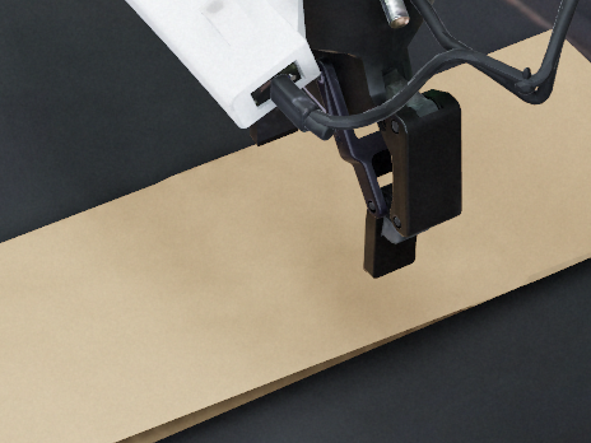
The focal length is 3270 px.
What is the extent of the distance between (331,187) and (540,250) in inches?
4.11

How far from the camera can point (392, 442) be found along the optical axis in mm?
1439

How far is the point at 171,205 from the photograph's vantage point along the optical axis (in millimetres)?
1537

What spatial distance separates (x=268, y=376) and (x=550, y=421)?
0.415ft

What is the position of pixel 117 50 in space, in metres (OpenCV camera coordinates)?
(-0.089, -0.086, 1.631)

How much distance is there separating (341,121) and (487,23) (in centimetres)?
47.3

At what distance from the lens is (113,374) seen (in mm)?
1445

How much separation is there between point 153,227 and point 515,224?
0.169 metres

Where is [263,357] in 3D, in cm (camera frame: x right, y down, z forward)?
(-1.4, 6.0, 145.8)

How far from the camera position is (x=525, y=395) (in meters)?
1.462

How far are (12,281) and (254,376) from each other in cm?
12.7

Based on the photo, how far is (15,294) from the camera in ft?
4.877

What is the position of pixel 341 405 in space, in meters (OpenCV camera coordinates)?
(0.021, 0.082, 1.455)

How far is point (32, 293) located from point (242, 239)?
0.103 m

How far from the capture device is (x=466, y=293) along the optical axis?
4.913 ft

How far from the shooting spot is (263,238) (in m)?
1.520

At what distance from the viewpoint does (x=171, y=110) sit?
1.599 m

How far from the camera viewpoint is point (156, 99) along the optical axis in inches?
63.16
